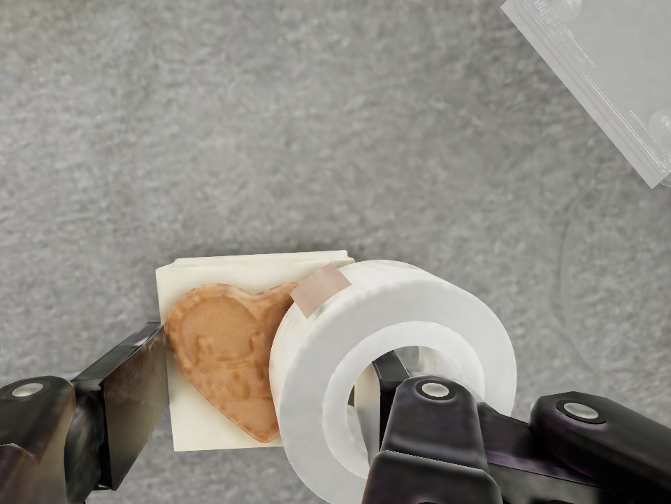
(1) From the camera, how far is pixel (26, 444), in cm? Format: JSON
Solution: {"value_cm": 4.2}
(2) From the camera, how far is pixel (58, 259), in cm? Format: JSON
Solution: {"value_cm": 12.4}
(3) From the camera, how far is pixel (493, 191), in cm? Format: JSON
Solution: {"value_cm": 13.6}
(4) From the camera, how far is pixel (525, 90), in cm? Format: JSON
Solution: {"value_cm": 13.2}
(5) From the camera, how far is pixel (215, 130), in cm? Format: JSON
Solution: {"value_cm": 12.1}
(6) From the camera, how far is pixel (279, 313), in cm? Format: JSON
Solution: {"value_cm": 9.4}
